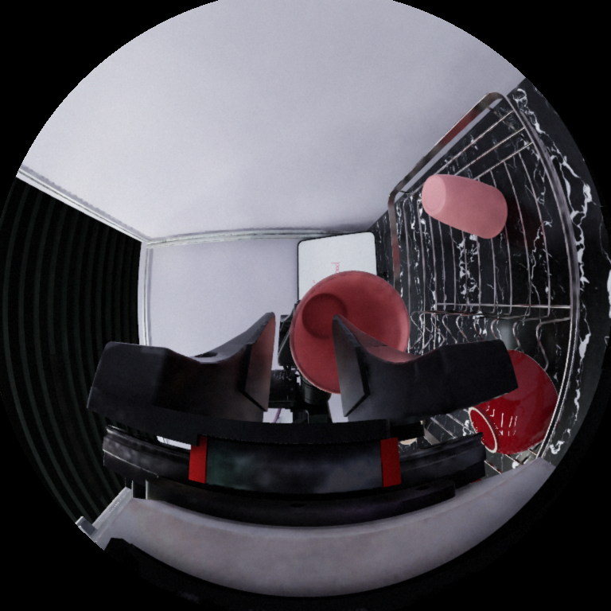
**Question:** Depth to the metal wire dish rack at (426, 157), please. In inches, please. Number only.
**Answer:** 8.8

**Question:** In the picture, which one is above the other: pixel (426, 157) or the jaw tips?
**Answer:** pixel (426, 157)

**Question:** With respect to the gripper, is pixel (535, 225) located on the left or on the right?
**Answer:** right

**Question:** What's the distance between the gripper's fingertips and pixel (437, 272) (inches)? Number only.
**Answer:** 14.9

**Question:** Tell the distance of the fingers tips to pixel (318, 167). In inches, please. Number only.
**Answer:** 16.7

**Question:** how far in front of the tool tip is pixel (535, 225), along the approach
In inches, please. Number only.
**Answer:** 3.3

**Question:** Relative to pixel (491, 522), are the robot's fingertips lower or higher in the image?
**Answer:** higher

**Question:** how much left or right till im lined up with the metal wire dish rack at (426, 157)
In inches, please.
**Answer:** 6.9 right

